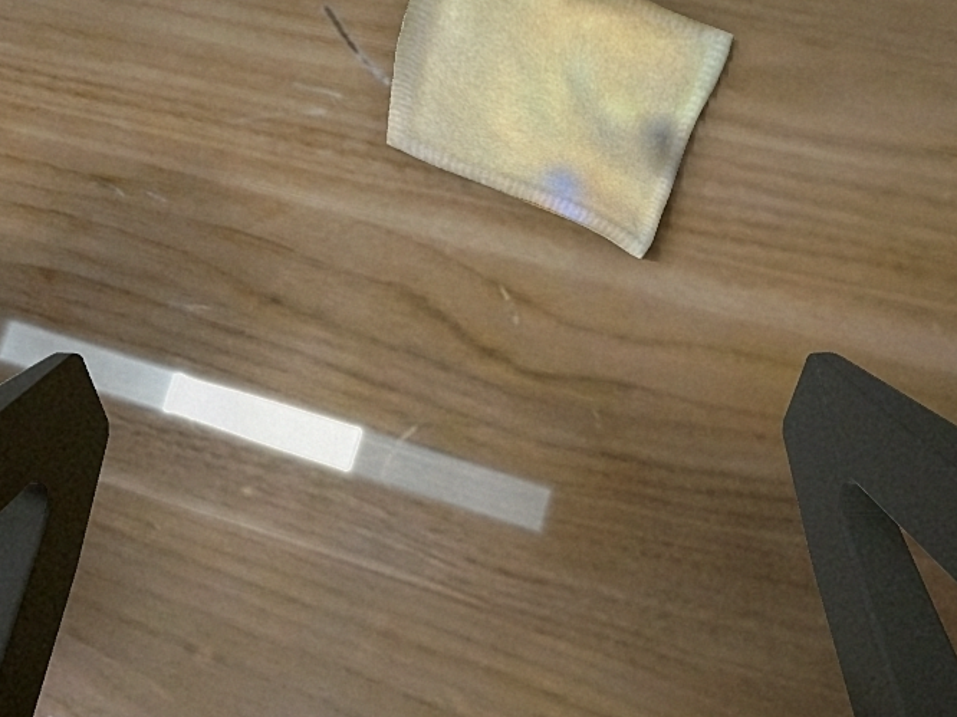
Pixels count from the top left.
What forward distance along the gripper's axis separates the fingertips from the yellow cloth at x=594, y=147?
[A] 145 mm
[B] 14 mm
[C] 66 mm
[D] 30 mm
A

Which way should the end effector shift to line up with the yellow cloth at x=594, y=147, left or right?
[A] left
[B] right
B

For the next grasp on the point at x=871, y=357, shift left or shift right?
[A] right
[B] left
A

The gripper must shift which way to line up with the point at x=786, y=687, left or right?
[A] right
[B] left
A

